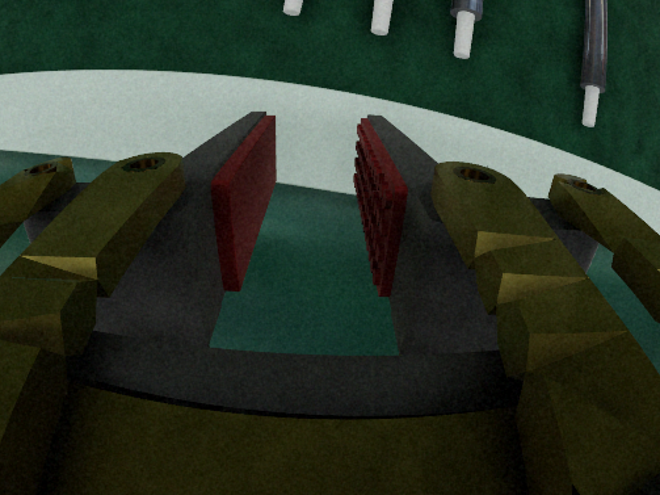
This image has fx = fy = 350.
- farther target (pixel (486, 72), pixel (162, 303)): Pixel (486, 72)
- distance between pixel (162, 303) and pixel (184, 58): 5.8 inches
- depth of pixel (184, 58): 5.7 inches
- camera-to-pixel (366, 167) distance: 3.2 inches
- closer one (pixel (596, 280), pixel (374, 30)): Pixel (374, 30)
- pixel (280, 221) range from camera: 6.6 inches
